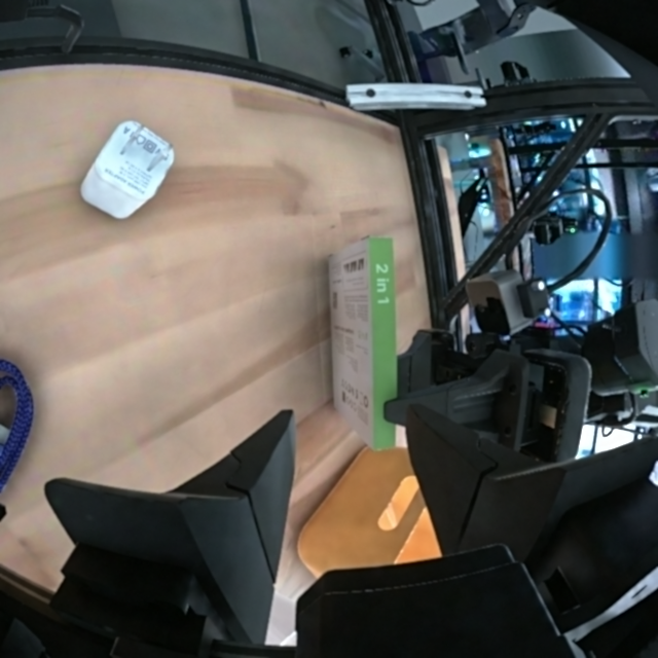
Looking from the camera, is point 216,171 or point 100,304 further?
point 216,171

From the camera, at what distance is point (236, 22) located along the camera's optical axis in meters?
1.014

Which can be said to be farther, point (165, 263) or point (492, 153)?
point (492, 153)

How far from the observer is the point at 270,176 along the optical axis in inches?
7.58

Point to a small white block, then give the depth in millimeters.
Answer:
(151, 156), 103 millimeters

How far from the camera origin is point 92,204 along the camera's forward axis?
0.109 meters

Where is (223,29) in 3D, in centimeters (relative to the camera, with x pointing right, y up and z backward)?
(-45.0, 127.9, -97.2)

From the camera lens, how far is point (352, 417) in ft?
0.678

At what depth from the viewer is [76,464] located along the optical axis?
0.107 meters

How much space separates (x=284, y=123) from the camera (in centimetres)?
19.8

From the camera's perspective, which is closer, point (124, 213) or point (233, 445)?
point (124, 213)

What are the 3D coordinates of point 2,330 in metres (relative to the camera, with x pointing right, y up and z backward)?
(-0.125, -0.001, -0.084)

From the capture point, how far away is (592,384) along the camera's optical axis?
187mm

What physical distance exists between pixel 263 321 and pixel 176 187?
0.090 metres

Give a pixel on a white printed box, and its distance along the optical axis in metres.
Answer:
(352, 292), 0.193 metres

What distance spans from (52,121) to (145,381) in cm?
12.7

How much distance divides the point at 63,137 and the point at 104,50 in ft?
0.195

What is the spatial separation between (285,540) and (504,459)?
205 mm

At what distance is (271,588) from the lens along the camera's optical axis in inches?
2.57
